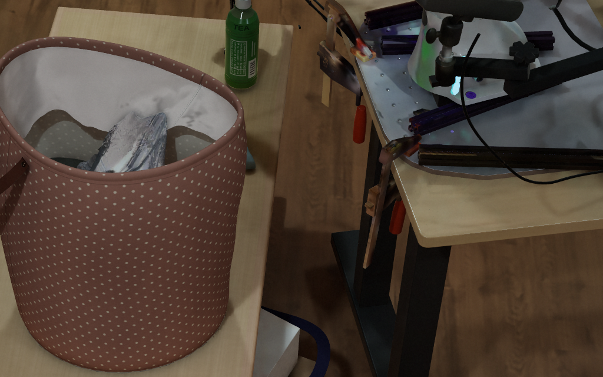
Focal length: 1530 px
estimated depth of the green bottle at 239,65: 2.97 metres.
the spot at 487,212 or the spot at 301,275 nearer camera: The spot at 487,212.
the spot at 237,326 depth: 2.56 metres.
estimated depth of the spot at 244,122: 2.27 metres.
the spot at 515,326 camera distance: 3.20 metres.
est. distance the green bottle at 239,65 to the spot at 420,366: 0.68 metres.
the spot at 391,209 distance from viewpoint: 2.92 metres.
line length the spot at 391,209 to the spot at 487,212: 0.54 metres.
